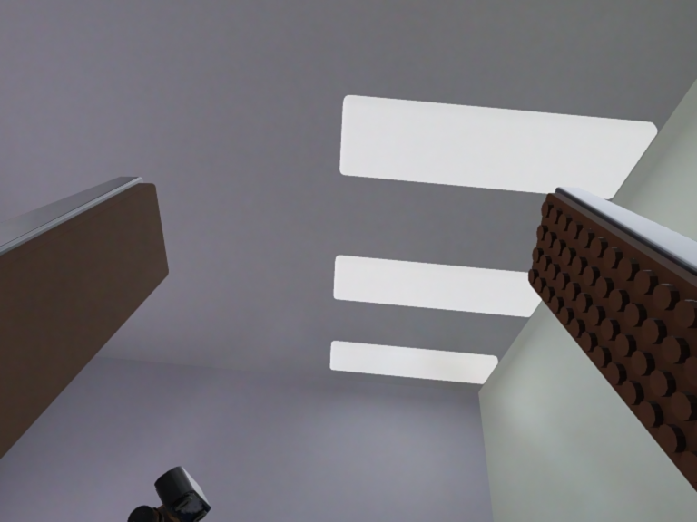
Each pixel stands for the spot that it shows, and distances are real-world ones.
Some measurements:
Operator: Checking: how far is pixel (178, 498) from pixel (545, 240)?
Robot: 69.0 cm
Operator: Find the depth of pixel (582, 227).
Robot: 7.3 cm
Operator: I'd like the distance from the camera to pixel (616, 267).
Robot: 6.3 cm
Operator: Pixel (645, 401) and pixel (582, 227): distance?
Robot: 2.9 cm
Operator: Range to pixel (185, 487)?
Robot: 62.9 cm
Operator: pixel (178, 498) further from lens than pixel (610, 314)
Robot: yes
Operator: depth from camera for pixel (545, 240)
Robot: 8.5 cm
